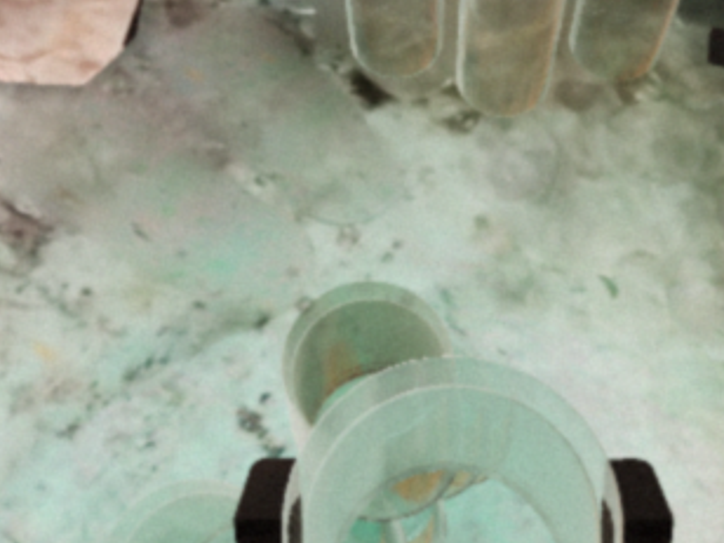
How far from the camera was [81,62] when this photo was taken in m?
0.72

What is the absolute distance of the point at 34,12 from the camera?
0.74 m

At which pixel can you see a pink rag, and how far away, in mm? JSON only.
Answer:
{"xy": [50, 15], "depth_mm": 746}

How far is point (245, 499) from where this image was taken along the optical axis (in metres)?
0.15

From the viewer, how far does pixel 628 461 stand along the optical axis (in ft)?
0.51
